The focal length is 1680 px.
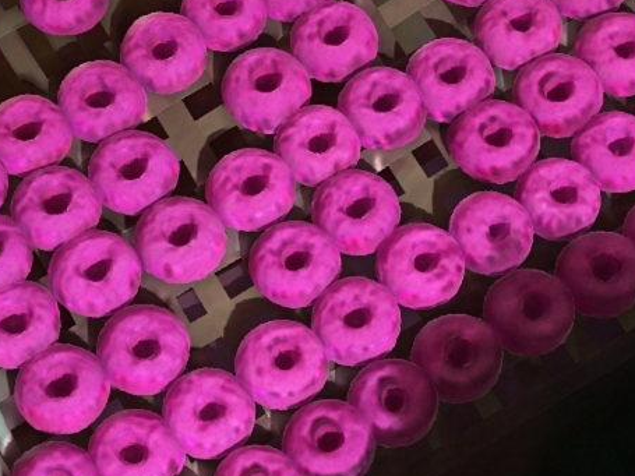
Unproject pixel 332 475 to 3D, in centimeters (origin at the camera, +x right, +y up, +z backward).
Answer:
(0.9, -14.6, -102.7)

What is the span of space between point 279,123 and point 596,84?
21.3cm

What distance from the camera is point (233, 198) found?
3.547ft

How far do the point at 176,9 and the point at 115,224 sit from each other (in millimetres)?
159

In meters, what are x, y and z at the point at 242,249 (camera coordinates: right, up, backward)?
(-0.049, -0.007, -1.098)

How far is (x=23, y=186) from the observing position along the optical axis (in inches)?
42.33

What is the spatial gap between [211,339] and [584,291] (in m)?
0.241

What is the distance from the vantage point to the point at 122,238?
1.079 metres

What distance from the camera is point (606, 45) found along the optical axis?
113.1 cm

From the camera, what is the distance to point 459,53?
1.122 m

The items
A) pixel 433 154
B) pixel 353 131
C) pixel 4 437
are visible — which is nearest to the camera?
pixel 4 437

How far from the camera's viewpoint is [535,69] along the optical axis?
1.125m

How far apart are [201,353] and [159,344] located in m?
0.036

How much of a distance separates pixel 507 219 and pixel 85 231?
0.890 ft

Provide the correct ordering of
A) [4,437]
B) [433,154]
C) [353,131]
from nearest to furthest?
[4,437]
[353,131]
[433,154]

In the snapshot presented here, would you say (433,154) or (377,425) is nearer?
(377,425)

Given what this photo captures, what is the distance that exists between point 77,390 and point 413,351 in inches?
8.40

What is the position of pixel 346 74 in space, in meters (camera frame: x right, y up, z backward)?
(0.020, 0.109, -1.128)

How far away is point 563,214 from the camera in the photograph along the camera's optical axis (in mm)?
1092

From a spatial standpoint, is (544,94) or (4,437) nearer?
(4,437)

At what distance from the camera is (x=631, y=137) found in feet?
3.658

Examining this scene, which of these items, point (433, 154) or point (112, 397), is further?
point (433, 154)

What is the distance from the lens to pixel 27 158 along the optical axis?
3.534 ft
